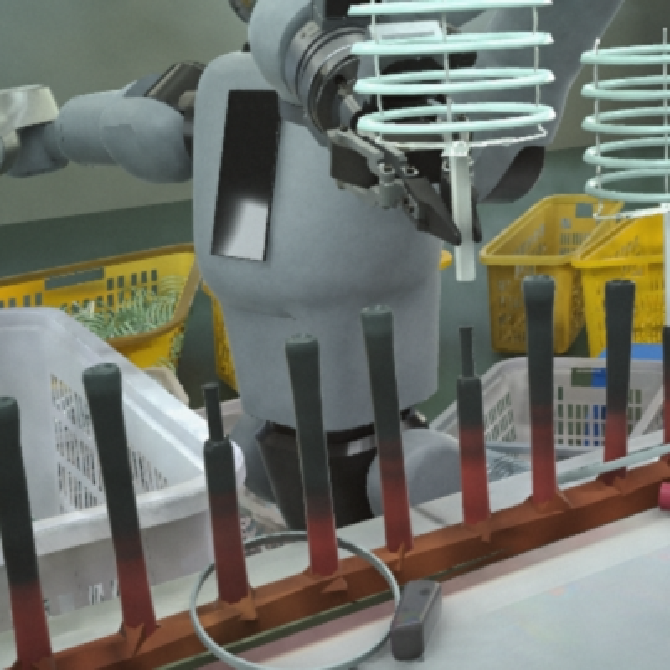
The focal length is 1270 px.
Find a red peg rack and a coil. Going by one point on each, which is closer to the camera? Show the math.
Red peg rack: at (566, 511), depth: about 78.3 cm
Coil: at (538, 118), depth: about 66.8 cm
Depths: 66.8 < 78.3
Closer: coil
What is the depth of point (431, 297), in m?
1.32
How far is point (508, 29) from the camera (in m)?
1.07
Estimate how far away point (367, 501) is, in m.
1.32
